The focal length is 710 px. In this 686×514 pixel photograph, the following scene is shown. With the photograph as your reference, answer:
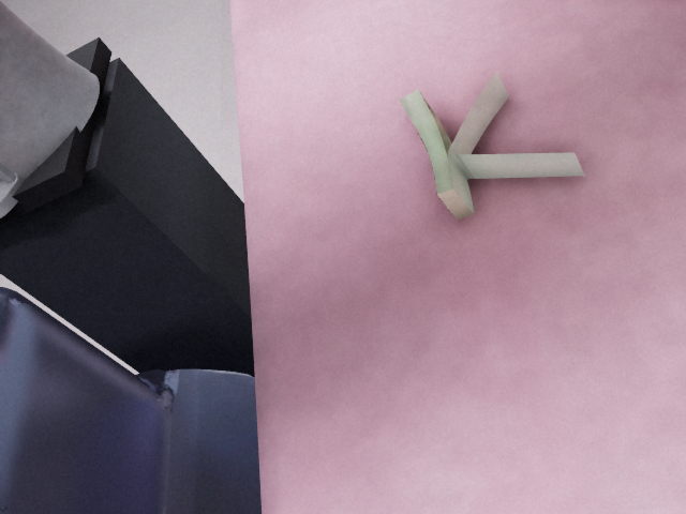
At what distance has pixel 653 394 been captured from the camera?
9.40 inches

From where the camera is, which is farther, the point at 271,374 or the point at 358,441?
the point at 271,374

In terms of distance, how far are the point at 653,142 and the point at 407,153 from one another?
117 mm

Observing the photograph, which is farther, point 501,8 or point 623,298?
point 501,8

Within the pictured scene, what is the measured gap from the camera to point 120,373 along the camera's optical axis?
51.5 centimetres

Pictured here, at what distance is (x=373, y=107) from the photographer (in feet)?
1.308

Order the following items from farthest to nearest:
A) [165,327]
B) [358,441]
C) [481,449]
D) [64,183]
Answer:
[165,327] → [64,183] → [358,441] → [481,449]

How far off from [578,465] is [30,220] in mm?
447

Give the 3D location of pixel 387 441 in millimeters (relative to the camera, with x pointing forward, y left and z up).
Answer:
(273, -17, -71)

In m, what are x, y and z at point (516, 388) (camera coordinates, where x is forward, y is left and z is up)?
(0.262, -0.064, -0.049)

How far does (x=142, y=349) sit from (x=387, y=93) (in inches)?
15.49

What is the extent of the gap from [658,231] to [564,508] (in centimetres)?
11.3

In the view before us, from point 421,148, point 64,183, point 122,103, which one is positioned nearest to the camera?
point 421,148

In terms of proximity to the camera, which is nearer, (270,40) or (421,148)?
(421,148)

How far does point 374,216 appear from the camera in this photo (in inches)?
13.68

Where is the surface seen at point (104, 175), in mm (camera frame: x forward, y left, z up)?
(512, 172, 59)

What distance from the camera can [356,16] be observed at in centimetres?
46.3

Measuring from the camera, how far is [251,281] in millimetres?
364

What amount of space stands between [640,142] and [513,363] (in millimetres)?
114

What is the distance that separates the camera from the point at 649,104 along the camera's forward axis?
0.312 m

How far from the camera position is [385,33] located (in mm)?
437

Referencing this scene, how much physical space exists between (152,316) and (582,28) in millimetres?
438

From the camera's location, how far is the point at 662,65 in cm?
32.2
